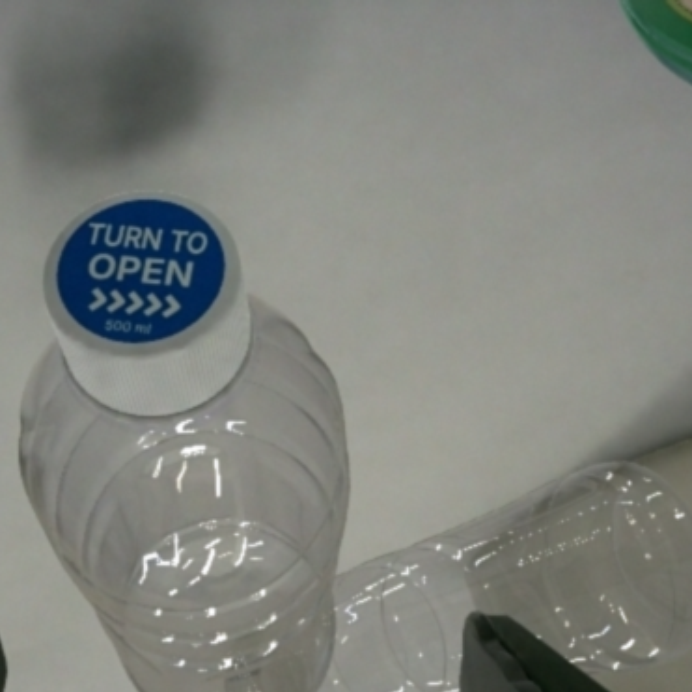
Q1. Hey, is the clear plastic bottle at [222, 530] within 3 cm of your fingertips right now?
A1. No.

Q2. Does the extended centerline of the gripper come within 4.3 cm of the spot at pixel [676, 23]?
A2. No.

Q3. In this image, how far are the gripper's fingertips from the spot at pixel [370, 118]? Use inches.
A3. 4.2 in.

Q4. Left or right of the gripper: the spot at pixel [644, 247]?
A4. Right.

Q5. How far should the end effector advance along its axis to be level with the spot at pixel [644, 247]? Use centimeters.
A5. 15.3 cm.

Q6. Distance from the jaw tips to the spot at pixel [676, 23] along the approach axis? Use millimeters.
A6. 48 mm.

